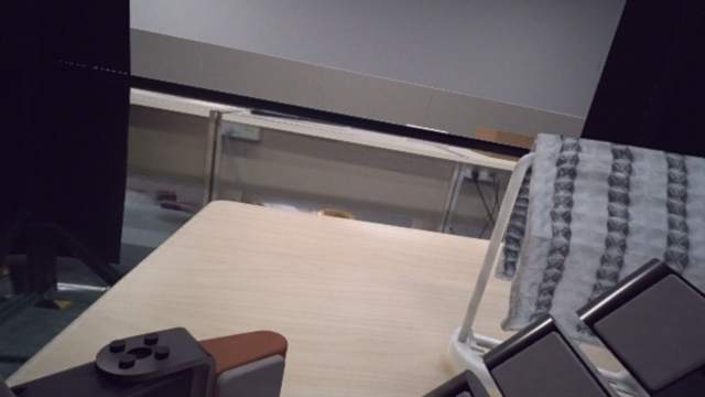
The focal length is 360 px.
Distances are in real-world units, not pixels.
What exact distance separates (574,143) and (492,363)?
7.17 inches

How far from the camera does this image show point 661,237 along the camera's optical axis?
0.729 feet

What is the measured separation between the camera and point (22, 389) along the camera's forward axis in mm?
83

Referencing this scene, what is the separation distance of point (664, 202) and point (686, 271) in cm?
4.4

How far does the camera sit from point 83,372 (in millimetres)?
91

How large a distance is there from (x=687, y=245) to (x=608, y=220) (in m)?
0.05

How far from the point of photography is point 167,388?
3.71 inches

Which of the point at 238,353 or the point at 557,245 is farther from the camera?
the point at 557,245

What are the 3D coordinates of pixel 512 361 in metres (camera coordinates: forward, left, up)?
(0.120, -0.054, -0.055)

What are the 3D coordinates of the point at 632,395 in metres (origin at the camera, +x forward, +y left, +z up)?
(0.301, -0.238, -0.167)

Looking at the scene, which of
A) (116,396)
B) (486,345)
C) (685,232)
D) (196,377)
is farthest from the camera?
(486,345)

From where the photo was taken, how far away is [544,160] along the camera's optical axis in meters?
0.24

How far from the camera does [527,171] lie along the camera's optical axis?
270 millimetres

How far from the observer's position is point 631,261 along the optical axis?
8.89 inches

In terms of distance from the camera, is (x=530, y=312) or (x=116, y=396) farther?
(x=530, y=312)

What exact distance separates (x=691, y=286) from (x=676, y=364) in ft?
0.07

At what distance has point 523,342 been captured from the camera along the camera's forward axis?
0.12 metres

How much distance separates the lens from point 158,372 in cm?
9.2

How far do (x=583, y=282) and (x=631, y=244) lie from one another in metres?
0.04

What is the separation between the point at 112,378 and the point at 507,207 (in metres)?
0.25

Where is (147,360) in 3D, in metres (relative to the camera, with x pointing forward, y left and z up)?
(0.095, 0.055, -0.043)

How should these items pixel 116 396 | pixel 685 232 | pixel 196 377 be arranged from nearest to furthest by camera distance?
pixel 116 396
pixel 196 377
pixel 685 232

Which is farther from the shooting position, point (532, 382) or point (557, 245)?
point (557, 245)
